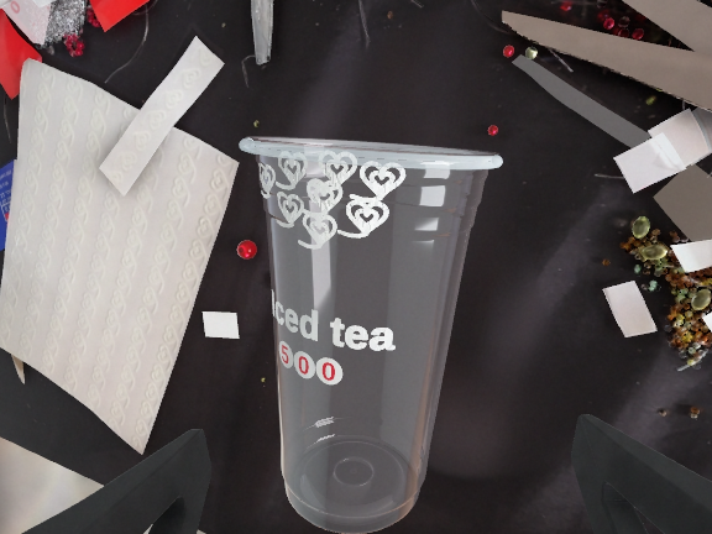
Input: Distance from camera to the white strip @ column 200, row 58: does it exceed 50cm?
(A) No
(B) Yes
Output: A
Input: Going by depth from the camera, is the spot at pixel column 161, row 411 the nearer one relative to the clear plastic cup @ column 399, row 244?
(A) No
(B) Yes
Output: A
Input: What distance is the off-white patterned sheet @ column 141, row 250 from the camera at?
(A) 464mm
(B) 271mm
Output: B
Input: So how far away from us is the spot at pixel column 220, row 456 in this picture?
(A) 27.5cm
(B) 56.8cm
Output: A
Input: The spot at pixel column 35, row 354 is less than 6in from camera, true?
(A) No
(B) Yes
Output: A
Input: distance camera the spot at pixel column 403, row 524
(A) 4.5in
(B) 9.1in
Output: B
